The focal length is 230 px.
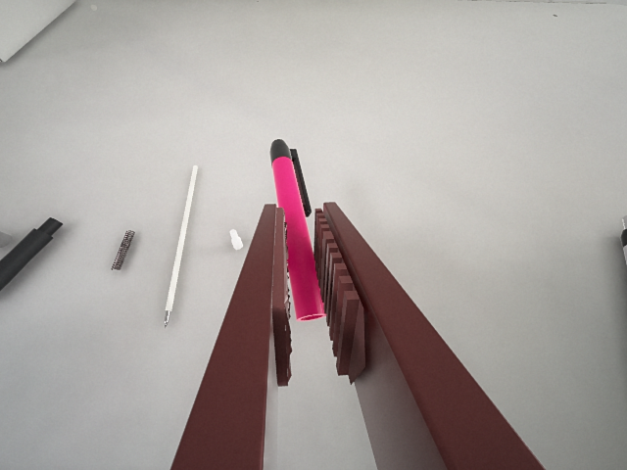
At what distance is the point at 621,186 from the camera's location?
196mm

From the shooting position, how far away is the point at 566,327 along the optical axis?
0.441 ft

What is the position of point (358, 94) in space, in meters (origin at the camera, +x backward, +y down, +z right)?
(-0.226, -0.133, 0.038)

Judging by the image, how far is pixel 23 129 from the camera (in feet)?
0.519

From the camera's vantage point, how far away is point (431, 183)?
0.176 metres

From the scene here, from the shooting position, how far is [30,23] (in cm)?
21.9

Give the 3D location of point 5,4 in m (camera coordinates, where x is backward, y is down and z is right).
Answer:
(-0.196, -0.227, -0.305)

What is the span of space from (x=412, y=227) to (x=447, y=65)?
0.229 m

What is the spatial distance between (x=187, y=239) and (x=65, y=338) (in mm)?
71

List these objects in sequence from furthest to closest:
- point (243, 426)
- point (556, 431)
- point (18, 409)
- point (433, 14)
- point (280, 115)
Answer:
point (433, 14) > point (280, 115) > point (556, 431) > point (18, 409) > point (243, 426)

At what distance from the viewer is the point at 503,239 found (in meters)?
0.158

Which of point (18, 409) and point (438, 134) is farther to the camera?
point (438, 134)

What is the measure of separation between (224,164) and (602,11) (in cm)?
61.2

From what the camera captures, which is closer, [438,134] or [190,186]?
[190,186]

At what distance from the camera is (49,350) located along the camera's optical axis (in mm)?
95

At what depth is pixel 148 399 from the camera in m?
0.092

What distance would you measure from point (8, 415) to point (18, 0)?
1.263 ft
